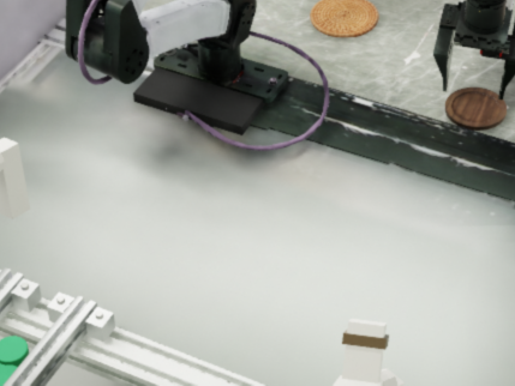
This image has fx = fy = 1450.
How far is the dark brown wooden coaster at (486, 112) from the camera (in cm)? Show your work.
Physical size: about 9.0 cm
Opposite edges: (445, 109), (506, 109)
Size in pixels = 506 - 445 = 61 px
Distance from the camera = focal length * physical size / size in pixels = 1450 * 9.0 / 61 = 213.9 cm
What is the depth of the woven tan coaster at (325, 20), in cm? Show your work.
Physical size: about 11.0 cm
Opposite edges: (310, 16), (379, 16)
Size in pixels = 379 - 310 = 69 px
Distance from the camera = focal length * physical size / size in pixels = 1450 * 11.0 / 69 = 231.2 cm
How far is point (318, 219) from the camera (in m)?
1.960
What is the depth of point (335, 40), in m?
2.261
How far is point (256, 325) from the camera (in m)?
1.824
